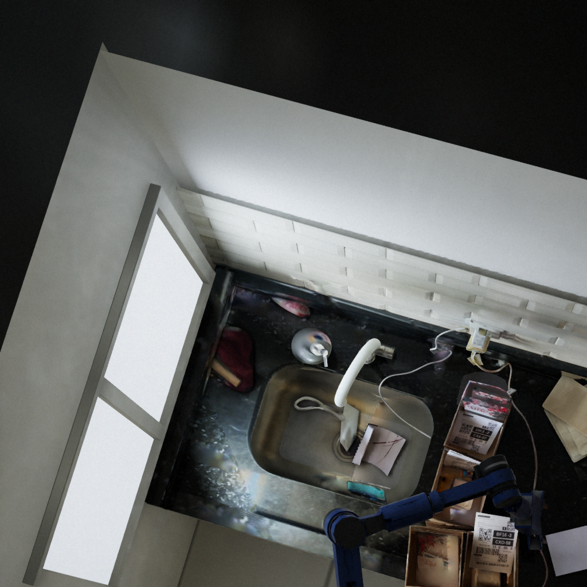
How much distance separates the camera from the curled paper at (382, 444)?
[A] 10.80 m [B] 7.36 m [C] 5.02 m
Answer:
C
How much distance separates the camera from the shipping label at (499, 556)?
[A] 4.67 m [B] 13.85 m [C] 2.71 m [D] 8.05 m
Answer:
A
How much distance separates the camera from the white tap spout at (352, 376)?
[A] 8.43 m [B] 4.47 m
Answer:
B
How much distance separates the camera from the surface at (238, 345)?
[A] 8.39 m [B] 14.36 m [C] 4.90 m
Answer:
C
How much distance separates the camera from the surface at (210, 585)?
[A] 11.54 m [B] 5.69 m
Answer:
B
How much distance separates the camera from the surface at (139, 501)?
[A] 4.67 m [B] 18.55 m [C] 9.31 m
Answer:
A
